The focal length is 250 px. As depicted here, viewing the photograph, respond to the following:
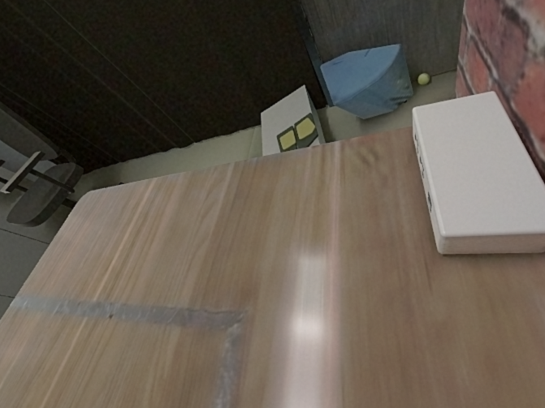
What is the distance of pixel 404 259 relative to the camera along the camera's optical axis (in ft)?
0.727

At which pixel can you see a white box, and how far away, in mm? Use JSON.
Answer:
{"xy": [473, 191], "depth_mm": 174}

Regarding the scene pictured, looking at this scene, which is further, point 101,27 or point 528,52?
point 101,27

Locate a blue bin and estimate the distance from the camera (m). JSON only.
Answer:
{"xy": [366, 82], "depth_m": 1.075}

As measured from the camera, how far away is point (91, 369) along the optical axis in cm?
34.2

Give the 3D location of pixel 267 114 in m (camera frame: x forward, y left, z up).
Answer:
(1.502, 0.007, 0.567)

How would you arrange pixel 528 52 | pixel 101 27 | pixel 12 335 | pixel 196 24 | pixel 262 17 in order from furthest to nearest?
pixel 101 27 → pixel 196 24 → pixel 262 17 → pixel 12 335 → pixel 528 52

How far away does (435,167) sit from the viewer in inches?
7.70

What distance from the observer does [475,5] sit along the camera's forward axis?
0.826 feet

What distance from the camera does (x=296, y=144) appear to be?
125.8 cm

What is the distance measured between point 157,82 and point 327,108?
1.145m

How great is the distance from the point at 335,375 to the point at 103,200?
1.704 feet

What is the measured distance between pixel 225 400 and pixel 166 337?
0.100 meters

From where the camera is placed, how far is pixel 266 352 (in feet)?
0.815

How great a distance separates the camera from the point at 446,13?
1048 millimetres

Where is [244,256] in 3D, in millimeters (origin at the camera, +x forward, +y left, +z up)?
(310, 28, -57)

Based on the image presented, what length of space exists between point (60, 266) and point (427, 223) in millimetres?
572

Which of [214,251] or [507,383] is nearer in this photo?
[507,383]

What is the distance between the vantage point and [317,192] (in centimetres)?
30.0
